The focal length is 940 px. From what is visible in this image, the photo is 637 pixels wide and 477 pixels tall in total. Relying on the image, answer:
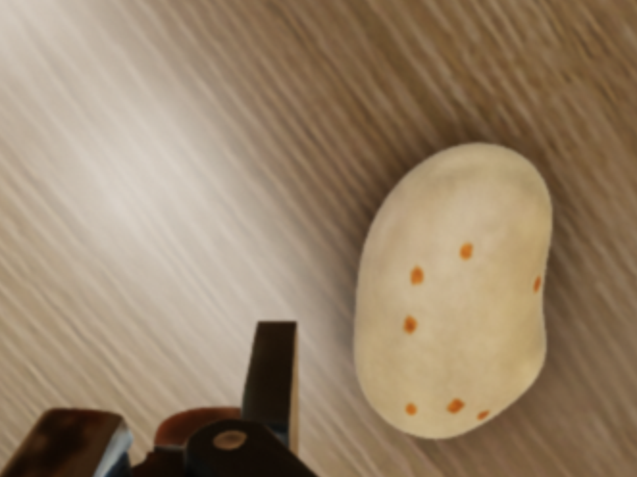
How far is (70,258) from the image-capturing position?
0.680 feet

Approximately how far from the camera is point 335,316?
213 millimetres

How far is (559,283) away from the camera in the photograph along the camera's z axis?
0.692 ft

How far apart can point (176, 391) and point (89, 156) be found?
5.9 cm

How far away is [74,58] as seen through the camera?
0.633 ft

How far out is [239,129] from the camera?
19.8cm

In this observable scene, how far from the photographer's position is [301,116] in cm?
19.8

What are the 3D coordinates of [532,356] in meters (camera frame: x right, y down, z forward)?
(0.042, 0.023, 0.189)

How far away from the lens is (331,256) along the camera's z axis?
0.682 ft

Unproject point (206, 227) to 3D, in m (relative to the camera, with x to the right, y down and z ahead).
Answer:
(-0.025, -0.002, 0.205)

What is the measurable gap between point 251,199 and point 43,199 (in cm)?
4.6

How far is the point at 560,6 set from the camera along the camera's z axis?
191 millimetres

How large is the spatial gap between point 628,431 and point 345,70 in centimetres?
10.7

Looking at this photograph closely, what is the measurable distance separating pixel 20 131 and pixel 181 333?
2.27 inches
